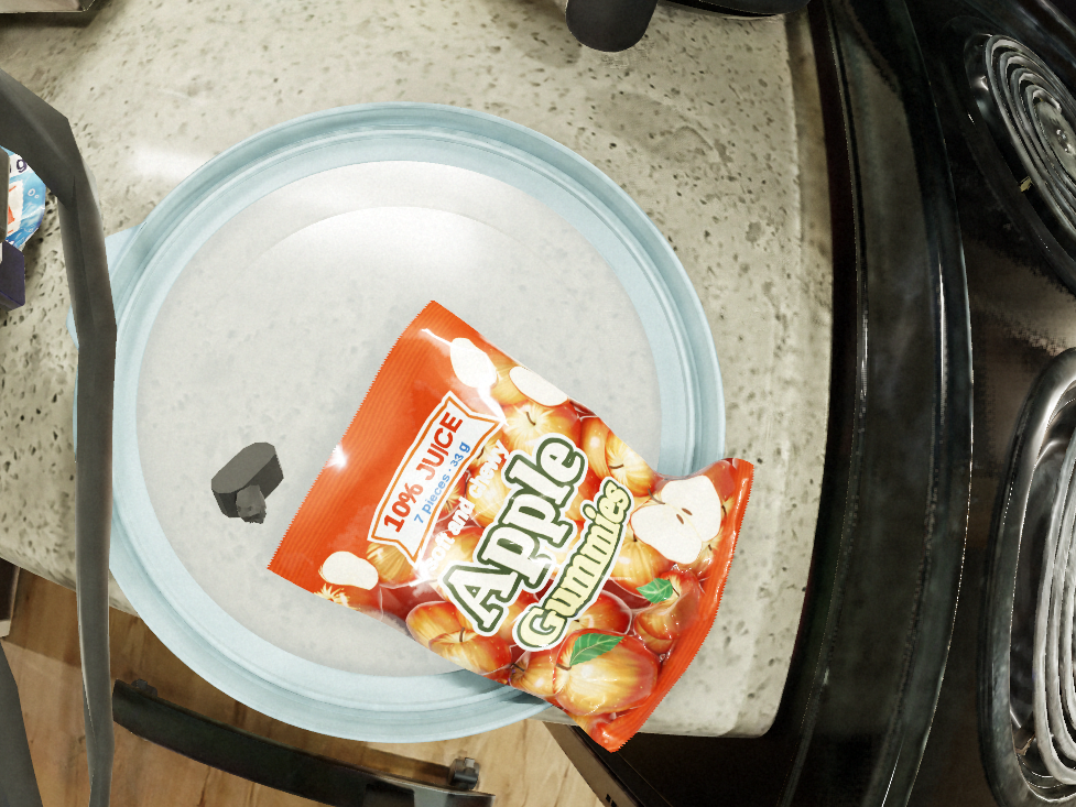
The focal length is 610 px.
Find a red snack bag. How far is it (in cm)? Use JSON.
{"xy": [521, 508], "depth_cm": 17.7}
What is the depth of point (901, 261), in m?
0.19
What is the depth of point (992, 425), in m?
0.17
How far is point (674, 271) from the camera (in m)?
0.21
